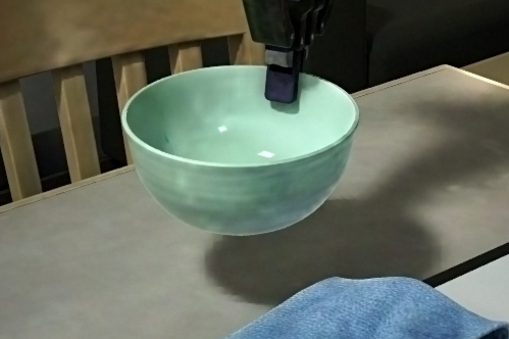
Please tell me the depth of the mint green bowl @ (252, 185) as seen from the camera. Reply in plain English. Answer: Maybe 746 millimetres.
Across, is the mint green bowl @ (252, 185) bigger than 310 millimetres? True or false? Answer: false
